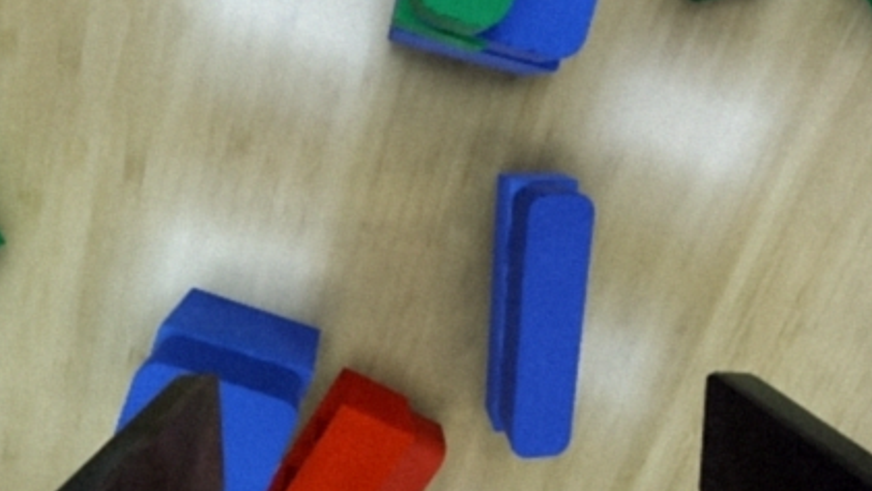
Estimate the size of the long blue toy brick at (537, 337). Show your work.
True span: about 12.8 cm
Edge pixels: (531, 457), (547, 174)
Apparent span = sqrt((547 - 531)^2 + (457 - 174)^2) = 283 px
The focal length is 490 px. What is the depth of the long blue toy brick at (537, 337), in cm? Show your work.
Depth = focal length * true span / apparent span = 490 * 12.8 / 283 = 22.2 cm
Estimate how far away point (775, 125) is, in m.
0.24
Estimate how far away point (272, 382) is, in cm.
18.7
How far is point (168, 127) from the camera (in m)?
0.21
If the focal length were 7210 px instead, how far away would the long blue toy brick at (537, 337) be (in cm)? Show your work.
Depth = focal length * true span / apparent span = 7210 * 12.8 / 283 = 326.1 cm
